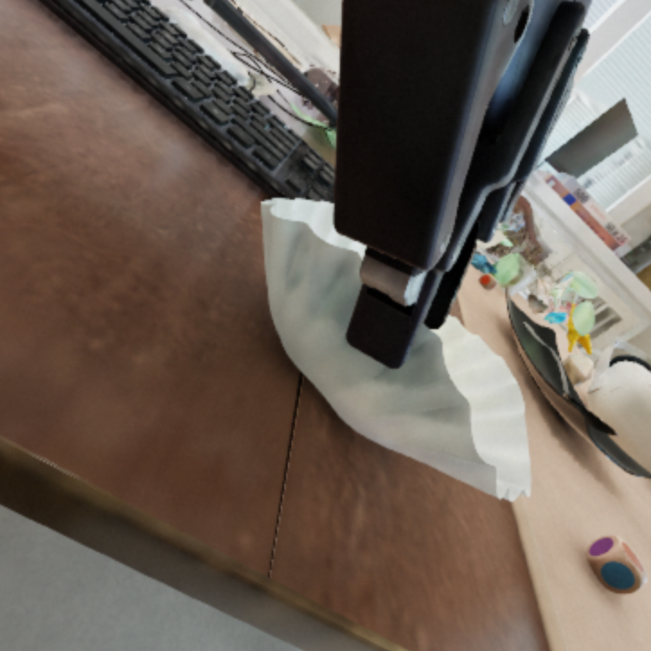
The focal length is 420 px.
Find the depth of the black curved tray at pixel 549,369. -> roughly 536 millimetres
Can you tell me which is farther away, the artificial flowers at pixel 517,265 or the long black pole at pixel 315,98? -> the artificial flowers
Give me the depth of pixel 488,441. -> roughly 199 millimetres
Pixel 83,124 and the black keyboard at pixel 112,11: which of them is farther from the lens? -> the black keyboard at pixel 112,11
